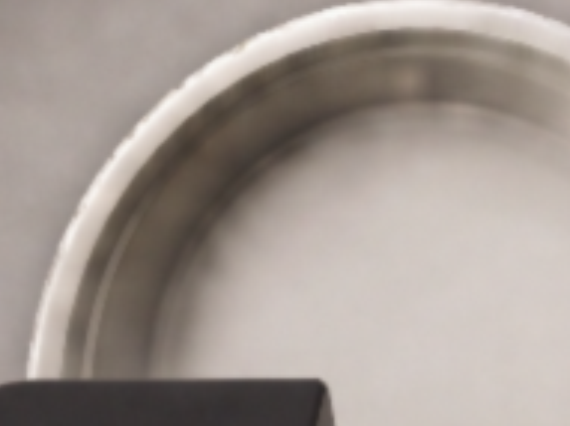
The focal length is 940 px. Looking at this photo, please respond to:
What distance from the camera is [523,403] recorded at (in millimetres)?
275

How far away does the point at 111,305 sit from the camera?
29.1cm

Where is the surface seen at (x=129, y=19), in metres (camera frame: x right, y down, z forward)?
(-0.052, -0.066, 0.325)

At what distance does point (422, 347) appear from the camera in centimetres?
28.4

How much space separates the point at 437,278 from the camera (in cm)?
28.7

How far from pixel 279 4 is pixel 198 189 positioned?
6.9 cm

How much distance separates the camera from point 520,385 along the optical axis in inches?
10.87

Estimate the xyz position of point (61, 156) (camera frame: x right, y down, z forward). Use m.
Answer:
(-0.071, -0.019, 0.320)

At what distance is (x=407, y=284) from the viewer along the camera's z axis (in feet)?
0.94

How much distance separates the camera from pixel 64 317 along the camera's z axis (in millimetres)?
285

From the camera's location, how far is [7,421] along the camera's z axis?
0.05 meters

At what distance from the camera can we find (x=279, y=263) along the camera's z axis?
0.976 ft

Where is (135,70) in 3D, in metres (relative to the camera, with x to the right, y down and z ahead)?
(-0.049, -0.048, 0.321)

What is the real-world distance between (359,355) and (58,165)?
11.6 centimetres
